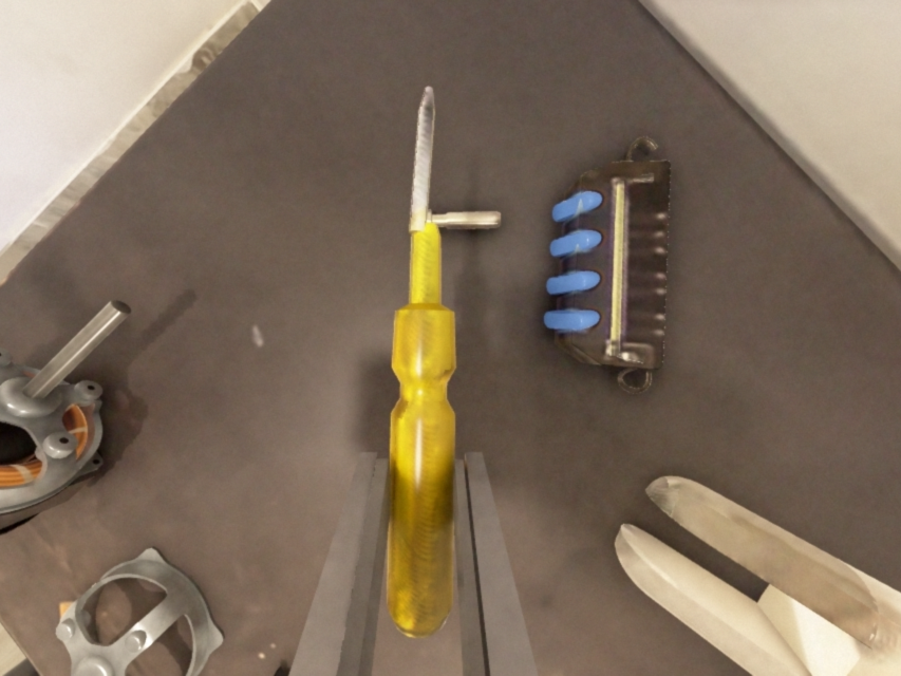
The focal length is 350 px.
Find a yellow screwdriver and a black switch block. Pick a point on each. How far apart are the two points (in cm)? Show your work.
Yellow screwdriver: at (412, 576), depth ≈ 8.1 cm
Black switch block: at (623, 273), depth ≈ 14.4 cm
Gap across the image ≈ 11.8 cm
Depth gap = 14.4 − 8.1 = 6.3 cm
Total distance = √(gap across the image² + depth gap²) = √(11.8² + 6.3²) = 13.4 cm
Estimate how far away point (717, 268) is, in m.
0.157
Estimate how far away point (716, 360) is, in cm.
15.7
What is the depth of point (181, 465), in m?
0.184
